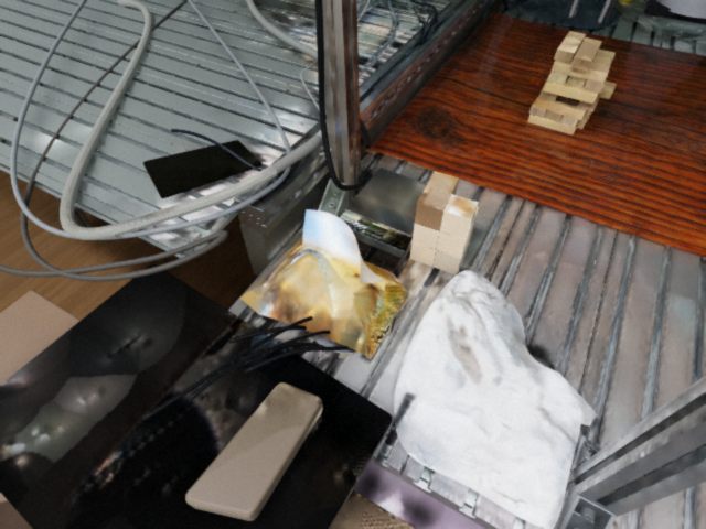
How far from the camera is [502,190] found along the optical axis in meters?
0.609

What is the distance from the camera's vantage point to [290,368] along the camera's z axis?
1.363 ft

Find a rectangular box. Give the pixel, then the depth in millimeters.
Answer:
[289, 424], 359 millimeters

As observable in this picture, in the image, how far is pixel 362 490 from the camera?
0.393 meters

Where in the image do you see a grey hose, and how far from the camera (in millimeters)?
(310,50), 660 millimeters

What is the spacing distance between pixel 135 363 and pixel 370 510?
0.849 feet

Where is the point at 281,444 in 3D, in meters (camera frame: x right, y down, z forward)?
(-0.058, 0.146, 0.349)

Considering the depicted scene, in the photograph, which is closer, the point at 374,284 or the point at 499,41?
the point at 374,284

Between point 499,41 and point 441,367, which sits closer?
point 441,367

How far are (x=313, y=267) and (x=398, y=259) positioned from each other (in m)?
0.120

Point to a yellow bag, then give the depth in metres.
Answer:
[290,287], 0.459 metres

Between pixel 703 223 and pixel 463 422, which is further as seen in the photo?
pixel 703 223

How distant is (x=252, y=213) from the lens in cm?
48.4

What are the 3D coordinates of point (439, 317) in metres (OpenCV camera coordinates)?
(0.092, 0.057, 0.458)

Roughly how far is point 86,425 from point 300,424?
0.193 meters

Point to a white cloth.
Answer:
(469, 331)

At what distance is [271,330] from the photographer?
435 mm

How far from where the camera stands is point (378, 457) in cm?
39.2

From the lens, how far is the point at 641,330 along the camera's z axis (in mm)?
465

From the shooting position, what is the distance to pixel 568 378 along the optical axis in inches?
16.89

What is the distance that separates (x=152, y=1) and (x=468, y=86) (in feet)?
2.139
